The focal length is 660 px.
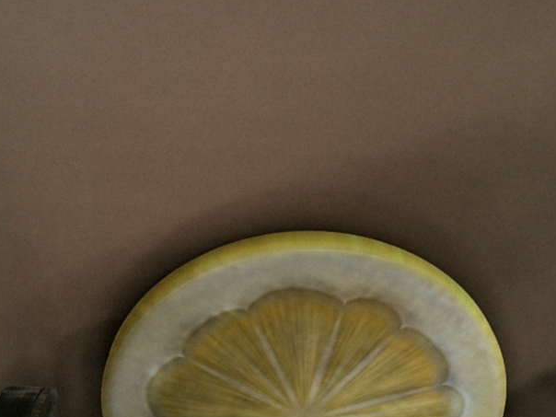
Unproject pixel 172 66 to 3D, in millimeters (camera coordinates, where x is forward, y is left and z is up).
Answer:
(79, 13, 17)

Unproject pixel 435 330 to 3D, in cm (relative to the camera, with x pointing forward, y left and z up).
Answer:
(9.1, -2.2, -1.7)

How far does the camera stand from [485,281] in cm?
9.3

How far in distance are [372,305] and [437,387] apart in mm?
18

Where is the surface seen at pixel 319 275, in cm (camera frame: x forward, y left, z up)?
(8.7, -0.5, -0.9)

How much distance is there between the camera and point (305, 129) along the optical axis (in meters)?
0.083

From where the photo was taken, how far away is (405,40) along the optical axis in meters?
0.078

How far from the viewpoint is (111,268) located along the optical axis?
91 mm

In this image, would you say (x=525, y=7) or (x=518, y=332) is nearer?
(x=525, y=7)

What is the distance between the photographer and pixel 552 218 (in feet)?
0.292

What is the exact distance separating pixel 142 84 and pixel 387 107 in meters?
0.030

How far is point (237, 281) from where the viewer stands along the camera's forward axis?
0.087m

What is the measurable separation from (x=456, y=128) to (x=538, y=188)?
14mm

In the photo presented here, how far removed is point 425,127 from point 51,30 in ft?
0.152

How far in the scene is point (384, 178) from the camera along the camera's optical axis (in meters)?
0.086

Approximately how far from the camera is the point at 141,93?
0.080m

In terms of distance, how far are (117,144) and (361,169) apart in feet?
0.102

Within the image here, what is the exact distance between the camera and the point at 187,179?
8.5 centimetres
